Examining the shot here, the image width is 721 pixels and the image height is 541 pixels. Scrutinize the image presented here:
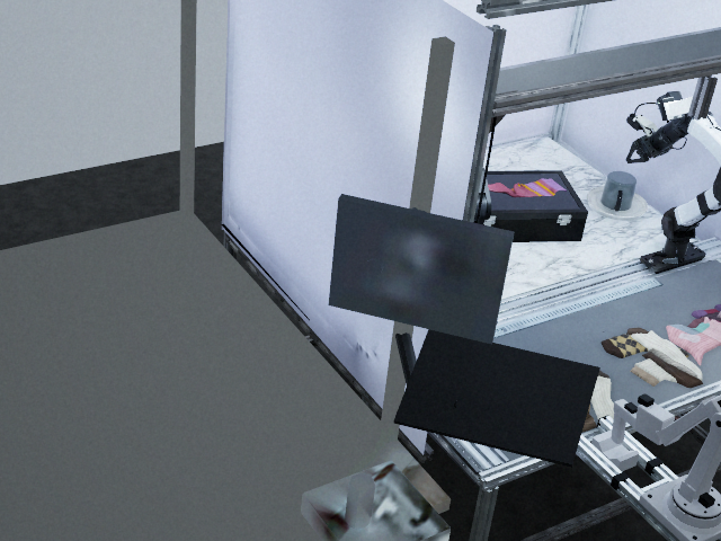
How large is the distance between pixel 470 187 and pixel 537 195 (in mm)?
1058

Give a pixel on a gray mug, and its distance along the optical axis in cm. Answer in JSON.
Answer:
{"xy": [616, 184], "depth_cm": 345.7}

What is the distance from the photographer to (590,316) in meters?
3.05

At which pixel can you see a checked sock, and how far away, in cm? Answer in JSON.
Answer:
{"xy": [617, 347], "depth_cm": 292.7}

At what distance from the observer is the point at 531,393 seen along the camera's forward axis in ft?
7.11

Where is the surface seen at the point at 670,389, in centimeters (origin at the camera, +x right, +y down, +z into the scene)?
(75.5, 28.9, 281.9)

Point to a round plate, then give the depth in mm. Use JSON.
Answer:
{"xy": [638, 205], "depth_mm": 3539}

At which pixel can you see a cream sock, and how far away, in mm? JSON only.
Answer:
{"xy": [653, 365], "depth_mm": 2881}

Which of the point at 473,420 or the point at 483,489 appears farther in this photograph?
the point at 483,489

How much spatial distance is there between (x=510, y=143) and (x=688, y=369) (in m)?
1.22

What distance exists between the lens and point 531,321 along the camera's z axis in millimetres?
2993

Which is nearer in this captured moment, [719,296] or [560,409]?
[560,409]

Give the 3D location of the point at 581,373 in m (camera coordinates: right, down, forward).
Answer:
(0.418, 0.194, 2.187)

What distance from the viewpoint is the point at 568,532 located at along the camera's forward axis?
10.669 ft

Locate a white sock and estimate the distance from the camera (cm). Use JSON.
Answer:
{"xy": [683, 364], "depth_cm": 289.1}

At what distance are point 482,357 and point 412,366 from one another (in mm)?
166

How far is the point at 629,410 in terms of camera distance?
2480 millimetres

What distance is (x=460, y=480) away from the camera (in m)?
3.57

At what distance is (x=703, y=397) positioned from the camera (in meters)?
2.80

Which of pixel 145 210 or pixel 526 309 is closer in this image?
pixel 526 309

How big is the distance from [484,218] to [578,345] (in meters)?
0.48

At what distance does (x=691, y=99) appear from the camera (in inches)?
101.07
